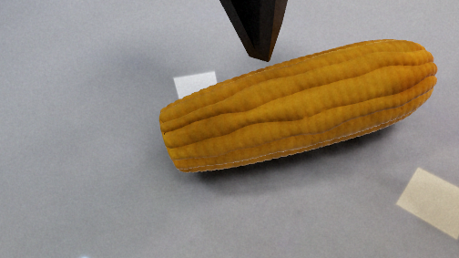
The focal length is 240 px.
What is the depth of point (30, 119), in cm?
19.2
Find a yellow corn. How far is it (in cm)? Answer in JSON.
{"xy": [399, 78], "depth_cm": 12.3}
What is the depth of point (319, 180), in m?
0.14
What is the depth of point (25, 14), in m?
0.32
